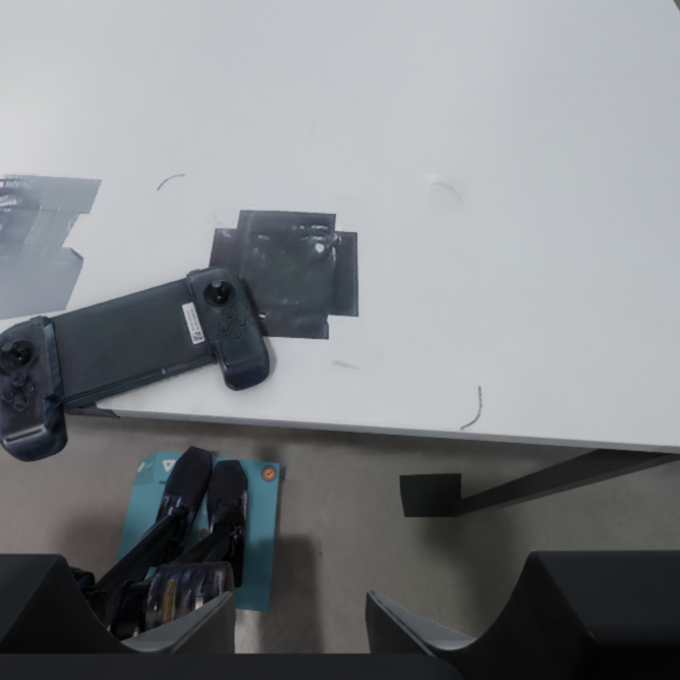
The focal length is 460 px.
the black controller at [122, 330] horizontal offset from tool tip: Left by 6 inches
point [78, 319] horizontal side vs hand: Left
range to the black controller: 16 inches
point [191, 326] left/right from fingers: Left by 4 inches
